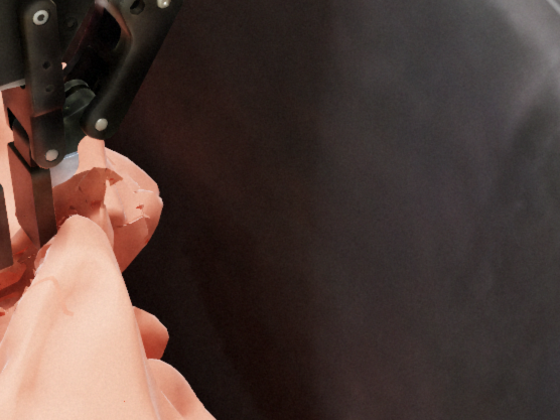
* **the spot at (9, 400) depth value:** 49.9 cm
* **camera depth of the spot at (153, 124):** 70.7 cm
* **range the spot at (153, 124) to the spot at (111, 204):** 8.2 cm
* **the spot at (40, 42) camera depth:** 49.8 cm
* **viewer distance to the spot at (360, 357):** 63.8 cm
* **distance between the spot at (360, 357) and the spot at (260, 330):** 8.3 cm
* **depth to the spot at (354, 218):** 61.7 cm
